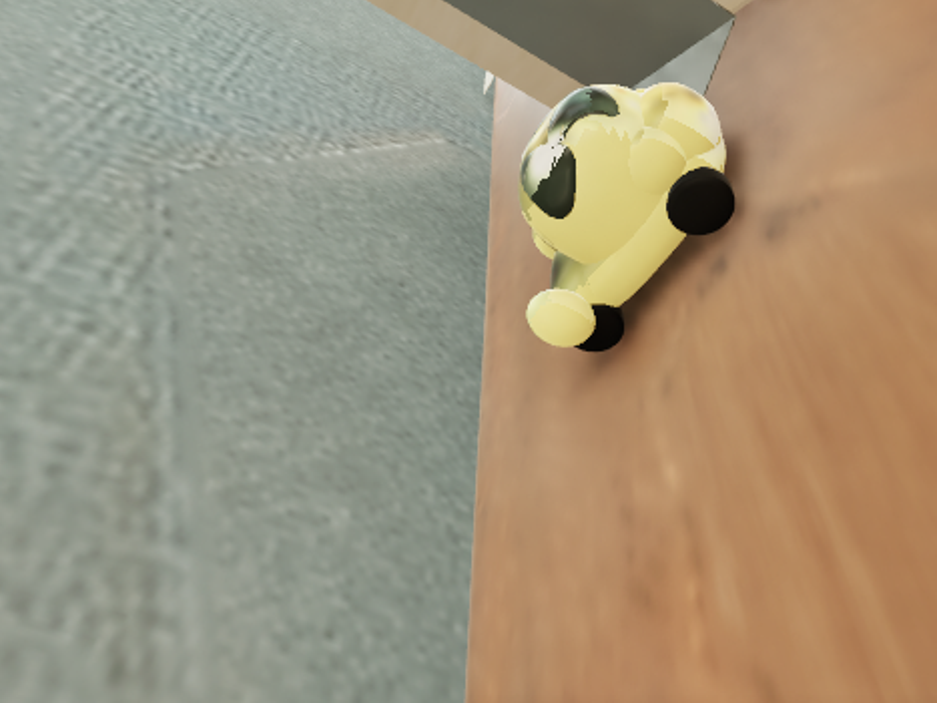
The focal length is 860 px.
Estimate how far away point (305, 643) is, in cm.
13.1
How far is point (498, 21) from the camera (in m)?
0.171
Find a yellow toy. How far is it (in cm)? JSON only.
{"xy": [637, 149], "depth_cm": 10.8}
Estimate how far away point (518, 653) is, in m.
0.113
